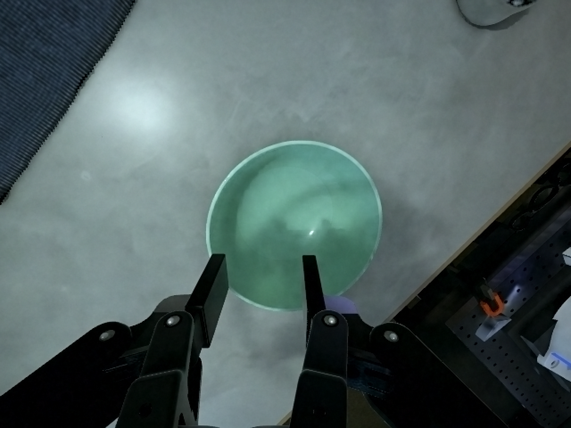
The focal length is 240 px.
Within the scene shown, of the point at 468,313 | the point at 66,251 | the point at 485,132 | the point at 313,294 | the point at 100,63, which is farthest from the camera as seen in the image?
the point at 468,313

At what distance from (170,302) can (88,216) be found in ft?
0.67

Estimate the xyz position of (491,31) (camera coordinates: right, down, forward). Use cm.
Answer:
(22.2, -19.7, 26.4)

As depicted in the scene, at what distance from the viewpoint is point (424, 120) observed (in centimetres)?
27.7

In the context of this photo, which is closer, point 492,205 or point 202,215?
point 202,215

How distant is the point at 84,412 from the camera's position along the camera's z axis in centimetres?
7.6

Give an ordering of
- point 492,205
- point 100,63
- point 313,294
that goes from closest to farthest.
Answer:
1. point 313,294
2. point 100,63
3. point 492,205

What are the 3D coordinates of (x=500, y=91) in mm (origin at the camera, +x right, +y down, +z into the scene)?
(251, -143, 286)

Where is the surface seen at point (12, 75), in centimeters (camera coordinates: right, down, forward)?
(-21.6, -11.0, 19.3)

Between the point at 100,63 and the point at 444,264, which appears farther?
the point at 444,264

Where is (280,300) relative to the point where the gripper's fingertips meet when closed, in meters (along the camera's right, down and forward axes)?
(0.007, 0.050, 0.102)

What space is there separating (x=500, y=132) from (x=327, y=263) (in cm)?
27.1

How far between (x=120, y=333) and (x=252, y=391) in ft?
1.09

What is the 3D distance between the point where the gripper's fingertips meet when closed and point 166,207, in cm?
16.5

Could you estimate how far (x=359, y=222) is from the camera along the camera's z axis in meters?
0.24

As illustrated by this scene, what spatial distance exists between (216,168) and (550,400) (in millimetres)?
750

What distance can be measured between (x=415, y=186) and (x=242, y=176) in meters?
0.21

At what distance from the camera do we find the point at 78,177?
0.22 metres

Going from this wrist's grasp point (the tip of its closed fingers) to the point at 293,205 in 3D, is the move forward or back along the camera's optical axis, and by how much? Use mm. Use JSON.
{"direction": "forward", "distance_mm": 140}

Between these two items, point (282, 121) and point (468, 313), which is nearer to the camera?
point (282, 121)

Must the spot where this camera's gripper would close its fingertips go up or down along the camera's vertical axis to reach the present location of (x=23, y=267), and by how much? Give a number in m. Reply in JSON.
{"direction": "down", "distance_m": 0.021}

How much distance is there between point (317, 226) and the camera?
0.901ft

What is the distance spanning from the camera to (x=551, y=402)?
1.566 ft

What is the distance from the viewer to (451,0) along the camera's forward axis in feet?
0.81

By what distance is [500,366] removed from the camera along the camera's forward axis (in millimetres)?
410

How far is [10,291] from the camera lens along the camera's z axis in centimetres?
23.9

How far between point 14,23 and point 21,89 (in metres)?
0.05
